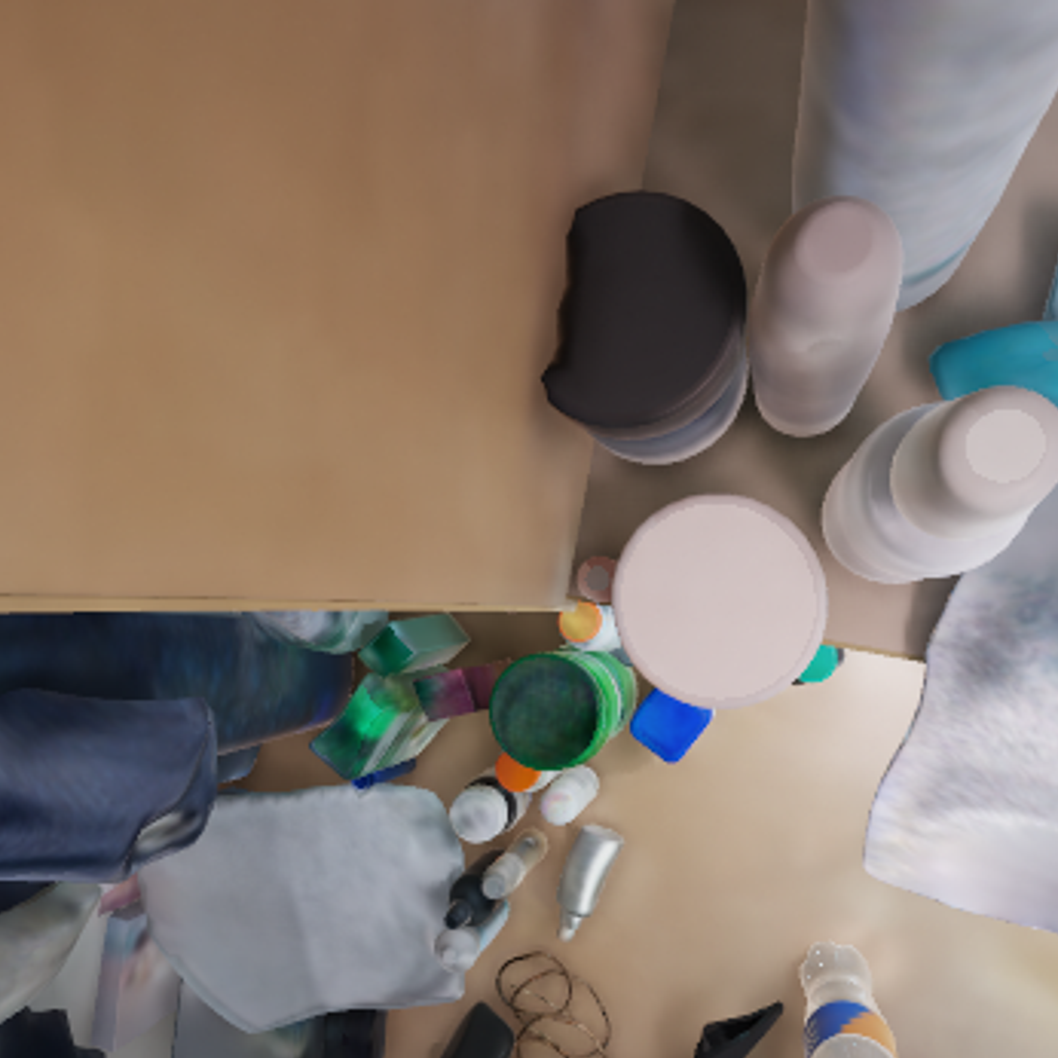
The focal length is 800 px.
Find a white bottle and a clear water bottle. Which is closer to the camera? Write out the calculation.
White bottle: at (928, 521), depth ~ 17.7 cm
Clear water bottle: at (839, 1041), depth ~ 57.2 cm
Comparison: 17.7 < 57.2
Closer: white bottle
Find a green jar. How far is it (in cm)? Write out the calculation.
Location: (570, 729)
Opposite edges: (490, 710), (619, 710)
Apparent size = 619 - 490 = 129 px
Physical size ~ 10.7 cm
Depth = focal length * physical size / apparent size = 800 * 10.7 / 129 = 66.4 cm
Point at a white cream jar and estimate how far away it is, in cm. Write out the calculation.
Location: (726, 561)
Opposite edges: (612, 600), (827, 600)
Apparent size = 827 - 612 = 215 px
Physical size ~ 6.8 cm
Depth = focal length * physical size / apparent size = 800 * 6.8 / 215 = 25.3 cm
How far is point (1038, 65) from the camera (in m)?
0.162
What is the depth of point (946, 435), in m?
0.155
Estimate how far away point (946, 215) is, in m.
0.221
